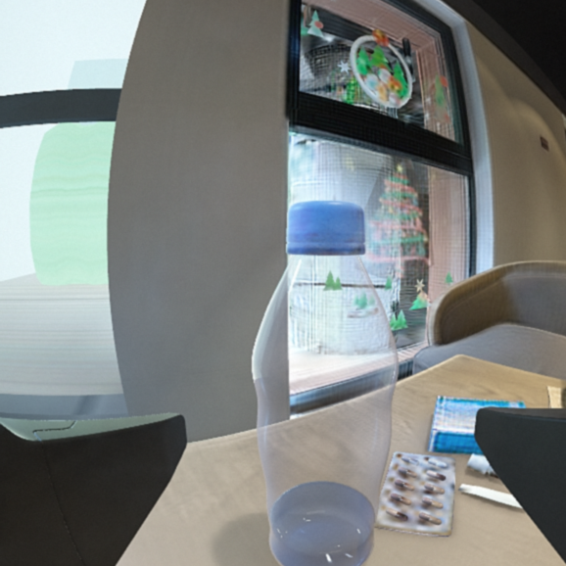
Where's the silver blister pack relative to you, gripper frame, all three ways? To get to the silver blister pack: 9.3 centimetres to the right, 11.6 centimetres down and 14.2 centimetres forward.
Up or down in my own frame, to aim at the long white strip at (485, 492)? Down, in the image.
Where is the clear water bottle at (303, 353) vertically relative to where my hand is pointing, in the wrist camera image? Offset is 2.3 centimetres up.
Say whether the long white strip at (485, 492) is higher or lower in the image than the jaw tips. In the image, the long white strip at (485, 492) appears lower than the jaw tips.
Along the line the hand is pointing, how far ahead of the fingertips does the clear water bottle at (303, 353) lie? Close to 2.5 centimetres.
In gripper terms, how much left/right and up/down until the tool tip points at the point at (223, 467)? You'd go 8.6 centimetres to the left and 11.1 centimetres down.
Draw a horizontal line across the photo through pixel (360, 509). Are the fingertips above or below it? The fingertips appear above pixel (360, 509) in the photo.
